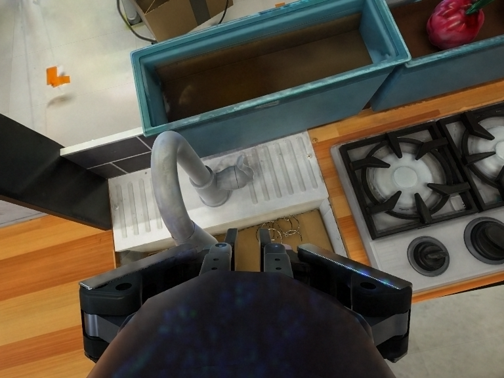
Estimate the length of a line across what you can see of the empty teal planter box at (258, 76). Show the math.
True size ≈ 26.4 cm
Endpoints: (139, 110), (402, 37)
Apparent size = √((402 - 139)² + (110 - 37)²) = 273 px
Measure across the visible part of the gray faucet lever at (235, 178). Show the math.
True size ≈ 3.4 cm
Endpoints: (227, 167), (242, 188)
Apparent size = √((242 - 227)² + (188 - 167)²) = 26 px
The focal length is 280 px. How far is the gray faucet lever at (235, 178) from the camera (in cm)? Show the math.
Distance = focal length · true size / apparent size = 280 · 3.4 / 26 = 36.6 cm
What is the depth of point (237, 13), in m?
1.253
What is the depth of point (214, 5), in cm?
121.7
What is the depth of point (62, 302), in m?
0.396
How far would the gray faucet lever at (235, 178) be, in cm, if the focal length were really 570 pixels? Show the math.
Distance = focal length · true size / apparent size = 570 · 3.4 / 26 = 74.5 cm
